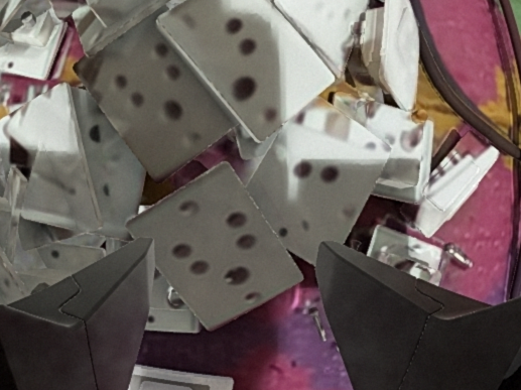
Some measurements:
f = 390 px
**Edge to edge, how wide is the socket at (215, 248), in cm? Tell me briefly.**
Around 4.3 cm across.

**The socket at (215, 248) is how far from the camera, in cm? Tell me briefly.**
About 13.5 cm from the camera.

